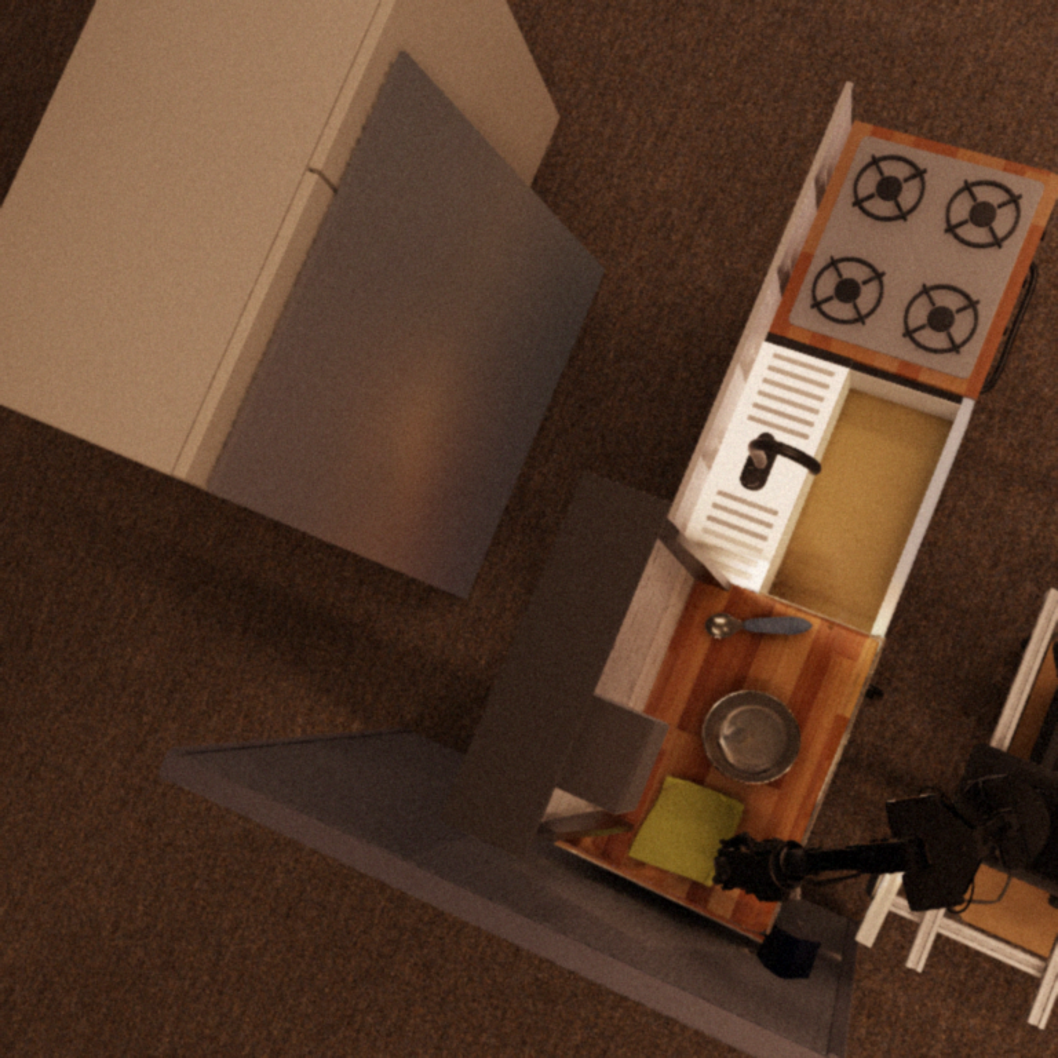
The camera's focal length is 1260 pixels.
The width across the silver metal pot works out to 0.12 meters.
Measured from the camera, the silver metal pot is 1.59 meters away.
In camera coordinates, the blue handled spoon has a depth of 1.59 meters.
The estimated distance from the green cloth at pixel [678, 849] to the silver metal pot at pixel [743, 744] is 0.15 meters.
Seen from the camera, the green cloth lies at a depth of 1.58 meters.
